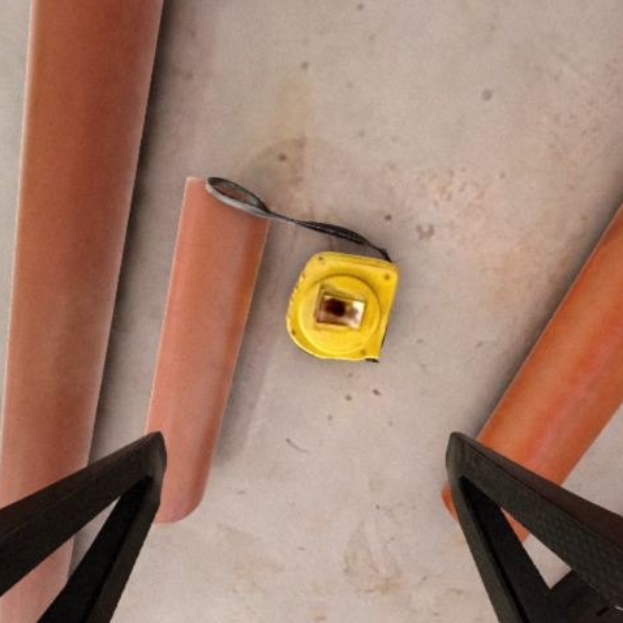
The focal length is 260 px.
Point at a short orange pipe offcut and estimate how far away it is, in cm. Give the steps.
Pixel: (188, 355)
Edges: (159, 348), (235, 361)
Apparent size = √((235 − 159)² + (361 − 348)²) = 77 px
Real size ≈ 5.3 cm
Depth = focal length × real size / apparent size = 260 × 5.3 / 77 = 17.9 cm
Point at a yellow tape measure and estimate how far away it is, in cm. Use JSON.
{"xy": [333, 291], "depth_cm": 17.8}
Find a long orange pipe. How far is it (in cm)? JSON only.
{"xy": [76, 197], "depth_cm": 15.7}
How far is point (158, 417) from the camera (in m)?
0.187
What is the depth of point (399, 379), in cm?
23.7
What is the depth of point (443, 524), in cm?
27.3
